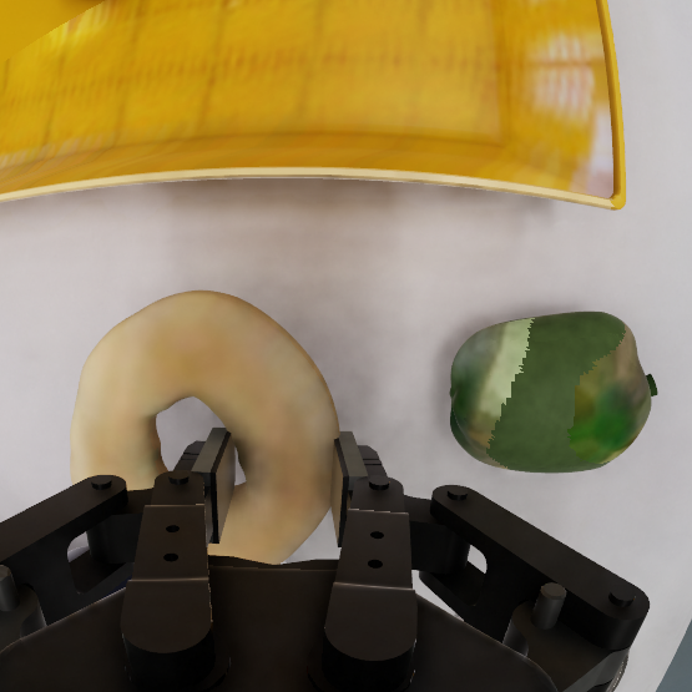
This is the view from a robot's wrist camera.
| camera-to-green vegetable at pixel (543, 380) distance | 15.2 cm |
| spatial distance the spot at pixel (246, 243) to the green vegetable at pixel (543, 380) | 13.3 cm |
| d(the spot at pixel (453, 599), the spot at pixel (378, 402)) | 11.8 cm |
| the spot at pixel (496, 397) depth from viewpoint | 15.6 cm |
